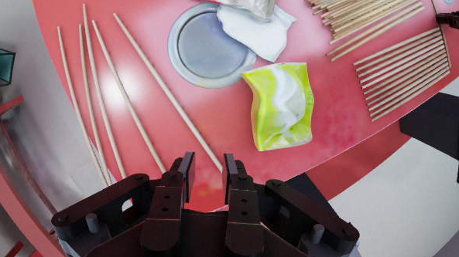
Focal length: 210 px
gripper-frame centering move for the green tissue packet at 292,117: Right by 93 mm; up by 21 mm.
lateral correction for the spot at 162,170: Left.
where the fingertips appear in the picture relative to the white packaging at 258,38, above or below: Below.
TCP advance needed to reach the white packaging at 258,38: 145 mm.
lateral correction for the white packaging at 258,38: Right.
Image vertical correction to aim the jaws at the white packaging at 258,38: Up.
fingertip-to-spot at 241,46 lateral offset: Right by 40 mm.
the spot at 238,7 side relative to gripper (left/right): Right.
